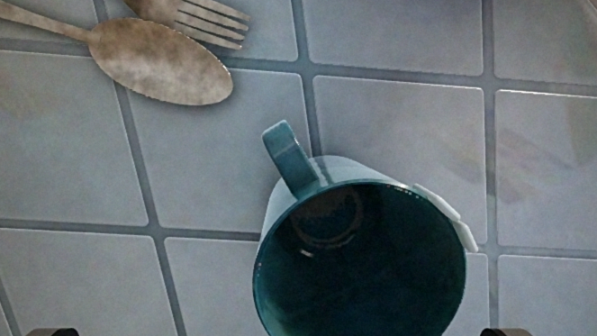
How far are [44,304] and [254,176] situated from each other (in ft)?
0.549

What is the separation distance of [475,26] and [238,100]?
0.148 meters

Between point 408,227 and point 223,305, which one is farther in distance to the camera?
point 223,305

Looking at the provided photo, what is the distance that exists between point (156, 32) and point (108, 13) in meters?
0.030

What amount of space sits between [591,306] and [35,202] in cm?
38.6

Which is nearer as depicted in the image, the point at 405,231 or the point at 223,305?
the point at 405,231

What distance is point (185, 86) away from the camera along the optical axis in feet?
0.656

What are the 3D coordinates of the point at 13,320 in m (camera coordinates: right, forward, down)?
(-0.194, 0.226, 0.103)

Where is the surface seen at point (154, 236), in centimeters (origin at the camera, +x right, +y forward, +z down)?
(-9.4, 22.3, 4.5)

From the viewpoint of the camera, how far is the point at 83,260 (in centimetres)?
22.1

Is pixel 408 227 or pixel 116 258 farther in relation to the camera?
pixel 116 258

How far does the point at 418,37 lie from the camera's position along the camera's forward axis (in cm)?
21.2

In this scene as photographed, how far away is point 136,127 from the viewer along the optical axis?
0.208m

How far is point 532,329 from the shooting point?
25.8cm

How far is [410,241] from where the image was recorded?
0.588ft

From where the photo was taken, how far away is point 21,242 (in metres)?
0.216

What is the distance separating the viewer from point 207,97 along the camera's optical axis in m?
0.198
